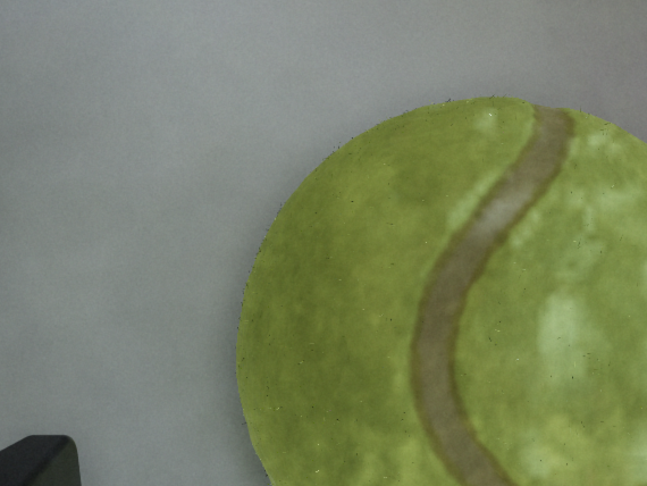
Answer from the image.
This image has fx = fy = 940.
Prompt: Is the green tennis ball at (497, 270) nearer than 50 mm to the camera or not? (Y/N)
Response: N.

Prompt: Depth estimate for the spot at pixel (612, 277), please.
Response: 88 mm.

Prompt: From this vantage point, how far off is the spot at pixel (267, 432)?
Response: 103 mm.

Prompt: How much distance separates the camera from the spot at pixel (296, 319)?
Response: 97 mm.

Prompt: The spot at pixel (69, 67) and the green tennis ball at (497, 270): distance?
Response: 97 mm.

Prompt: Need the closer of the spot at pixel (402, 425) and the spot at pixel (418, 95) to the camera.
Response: The spot at pixel (402, 425).

